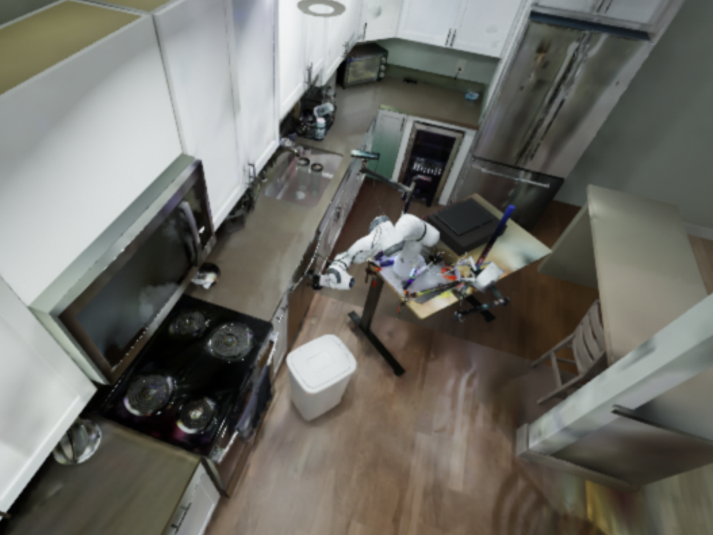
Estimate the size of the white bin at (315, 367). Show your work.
Physical size ~ 39.4 cm
Edge pixels: (293, 377), (348, 350)
Apparent size = sqrt((348 - 293)**2 + (377 - 350)**2) = 61 px
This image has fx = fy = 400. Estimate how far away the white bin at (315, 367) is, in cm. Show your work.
Depth = focal length * physical size / apparent size = 400 * 39.4 / 61 = 258.4 cm
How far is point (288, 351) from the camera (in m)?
3.124
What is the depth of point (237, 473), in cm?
243.0
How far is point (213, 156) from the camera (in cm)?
172.3
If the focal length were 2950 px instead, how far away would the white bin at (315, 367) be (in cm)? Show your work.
Depth = focal length * physical size / apparent size = 2950 * 39.4 / 61 = 1905.4 cm
